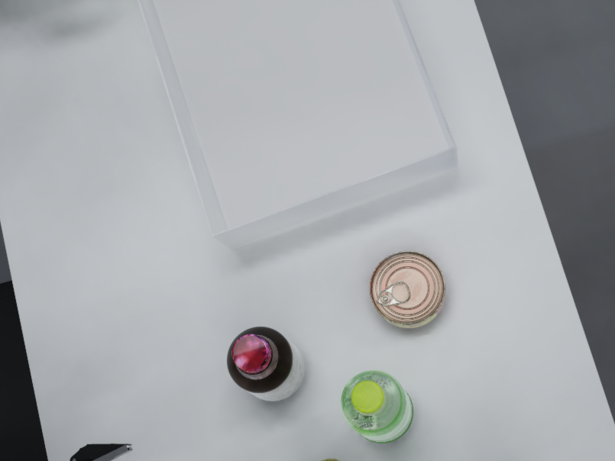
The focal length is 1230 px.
What's the range from the camera to the dark bottle seen at (x=277, y=383)? Measure in centimetres. Round it. Write numbers in words.
Answer:
one hundred nineteen centimetres
what depth is the surface at (x=488, y=59) at
Measure in centimetres. Round it. Write numbers in words.
Answer:
one hundred thirty-four centimetres
Does the white bin seen at (x=346, y=118) lie beyond 90 centimetres of the camera? Yes or no?
Answer:
yes
